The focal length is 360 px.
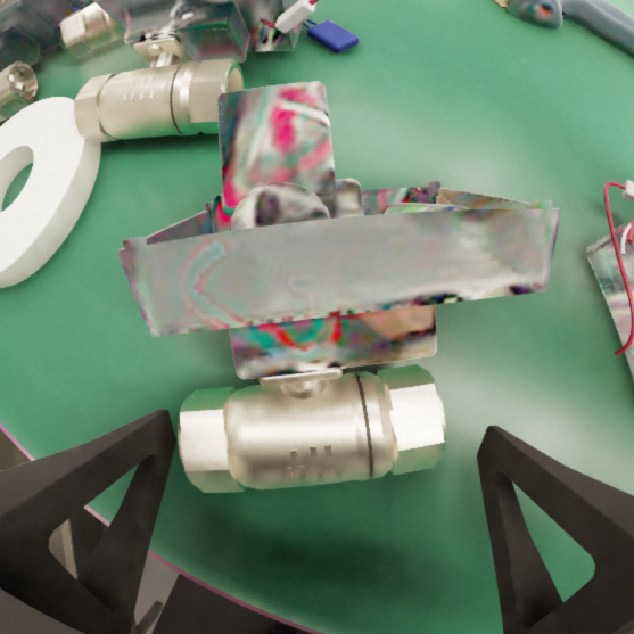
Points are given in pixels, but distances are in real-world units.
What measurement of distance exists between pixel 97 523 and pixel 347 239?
3.302ft

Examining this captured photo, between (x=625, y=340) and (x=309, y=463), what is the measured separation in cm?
15.6

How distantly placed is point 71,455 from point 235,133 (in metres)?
0.082

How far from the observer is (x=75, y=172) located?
0.134m

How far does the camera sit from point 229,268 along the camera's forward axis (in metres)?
0.065

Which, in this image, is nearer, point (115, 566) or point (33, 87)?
point (115, 566)

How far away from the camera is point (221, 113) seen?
2.97 inches

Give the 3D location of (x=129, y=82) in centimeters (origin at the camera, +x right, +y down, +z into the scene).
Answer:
(-8.4, -10.2, 12.1)

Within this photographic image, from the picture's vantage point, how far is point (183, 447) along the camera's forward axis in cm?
9.7

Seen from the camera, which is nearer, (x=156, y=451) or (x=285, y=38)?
(x=156, y=451)

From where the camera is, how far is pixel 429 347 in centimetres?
8.8

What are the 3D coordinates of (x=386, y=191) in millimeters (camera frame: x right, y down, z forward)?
(27, -48, 132)

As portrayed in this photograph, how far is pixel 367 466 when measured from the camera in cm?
9.7

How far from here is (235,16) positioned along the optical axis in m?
0.118

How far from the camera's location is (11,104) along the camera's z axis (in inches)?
5.80

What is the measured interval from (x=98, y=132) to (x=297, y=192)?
129mm

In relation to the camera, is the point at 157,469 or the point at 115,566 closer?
the point at 115,566
